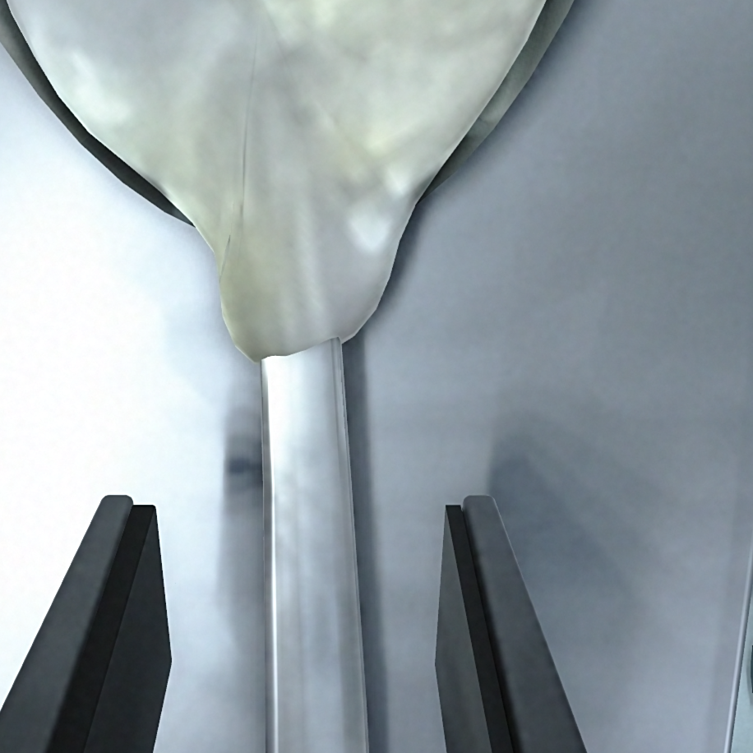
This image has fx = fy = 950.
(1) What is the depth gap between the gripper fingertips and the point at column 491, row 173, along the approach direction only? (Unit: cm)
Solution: about 5.4 centimeters
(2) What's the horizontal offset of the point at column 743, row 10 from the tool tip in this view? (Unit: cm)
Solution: right by 7.2 centimeters
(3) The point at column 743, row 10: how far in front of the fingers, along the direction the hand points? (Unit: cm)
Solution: about 6.2 centimeters
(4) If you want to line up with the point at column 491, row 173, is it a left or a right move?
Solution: right
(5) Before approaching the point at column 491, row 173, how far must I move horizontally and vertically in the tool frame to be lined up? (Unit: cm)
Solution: right by 3.1 centimeters, then up by 4.4 centimeters
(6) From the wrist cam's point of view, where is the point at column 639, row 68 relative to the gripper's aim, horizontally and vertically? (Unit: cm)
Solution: right by 5.5 centimeters, then up by 6.0 centimeters
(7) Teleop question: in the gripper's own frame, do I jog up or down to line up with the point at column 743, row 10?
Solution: up
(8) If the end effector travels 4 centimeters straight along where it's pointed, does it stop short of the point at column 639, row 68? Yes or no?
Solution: yes
